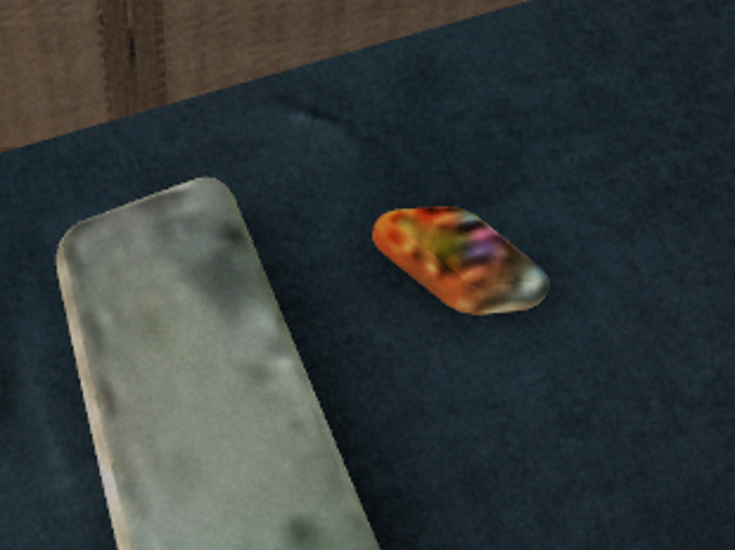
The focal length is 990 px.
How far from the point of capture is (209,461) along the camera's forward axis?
155mm

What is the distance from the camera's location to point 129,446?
154 millimetres

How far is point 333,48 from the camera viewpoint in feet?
3.710

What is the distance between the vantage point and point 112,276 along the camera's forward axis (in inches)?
6.78

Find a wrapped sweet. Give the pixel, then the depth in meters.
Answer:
[430, 257], 0.207 meters

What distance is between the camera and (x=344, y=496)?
156 millimetres

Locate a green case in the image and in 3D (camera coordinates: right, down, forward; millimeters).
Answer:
(209,470), at (-25, 31, 154)

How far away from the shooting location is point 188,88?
3.651 feet

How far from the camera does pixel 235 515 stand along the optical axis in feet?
0.493
